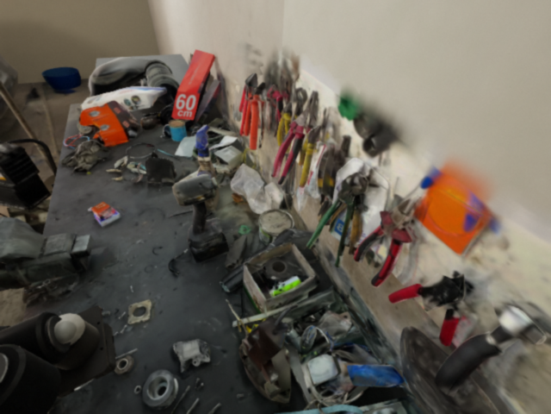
Prompt: Judging from the image, how far is pixel <73, 349> from the reddish-brown angular bracket at <273, 379>? Tell me briefly.
Response: approx 29.4 cm

Prompt: Say whether pixel <73, 349> sits closer to the lens than the open box at <263, 300> does. (yes/no)
Response: yes

Prompt: For this image, is the camera closer to pixel <177, 133> or not, when compared with the reddish-brown angular bracket at <273, 379>? (yes/no)
Response: no

Prompt: depth from camera for the pale rounded square block at <324, 371>
Tell me briefly.
Response: The pale rounded square block at <324, 371> sits about 47.6 cm away.

Prompt: Depth comparison between the dark grey rag at <95, 152> and pixel <46, 354>: which is farther? Tell me briefly.
Response: The dark grey rag at <95, 152> is the farther one.

